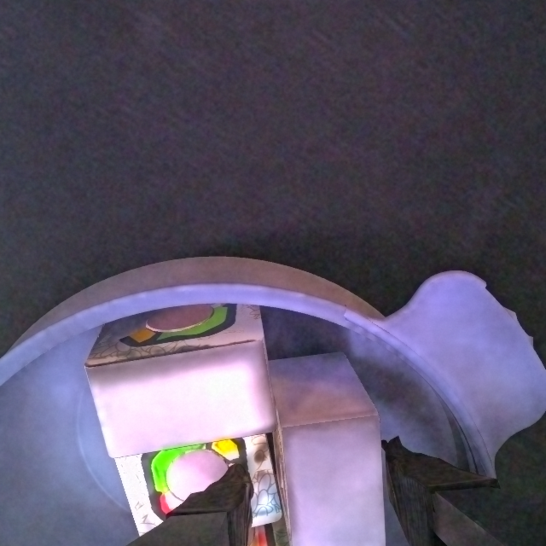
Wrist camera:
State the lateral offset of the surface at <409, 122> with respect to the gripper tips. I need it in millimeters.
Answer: For the surface at <409, 122>: 26 millimetres right.
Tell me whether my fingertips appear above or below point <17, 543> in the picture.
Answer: In the picture, the fingertips are above point <17, 543>.
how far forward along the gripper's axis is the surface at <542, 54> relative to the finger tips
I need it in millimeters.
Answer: Looks like 36 millimetres.
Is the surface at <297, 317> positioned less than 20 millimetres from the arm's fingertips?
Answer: no
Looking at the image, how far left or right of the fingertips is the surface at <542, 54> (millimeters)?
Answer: 60 millimetres right.
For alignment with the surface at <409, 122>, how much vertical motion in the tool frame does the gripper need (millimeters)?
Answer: Target offset 80 millimetres up.
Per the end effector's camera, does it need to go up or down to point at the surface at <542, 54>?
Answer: It's up.
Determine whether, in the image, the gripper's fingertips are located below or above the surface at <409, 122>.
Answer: In the image, the gripper's fingertips are below the surface at <409, 122>.
